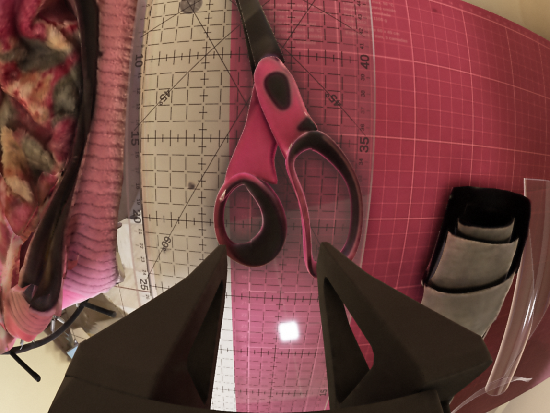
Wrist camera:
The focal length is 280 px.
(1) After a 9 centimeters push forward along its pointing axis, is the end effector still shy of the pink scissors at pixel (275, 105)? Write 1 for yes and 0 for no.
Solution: 0
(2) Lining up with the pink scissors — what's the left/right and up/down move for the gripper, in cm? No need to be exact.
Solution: 0 right and 5 up
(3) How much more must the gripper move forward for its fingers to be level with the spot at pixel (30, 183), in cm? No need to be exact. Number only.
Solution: 7
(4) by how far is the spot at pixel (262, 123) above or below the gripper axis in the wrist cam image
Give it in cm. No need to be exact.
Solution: 4 up
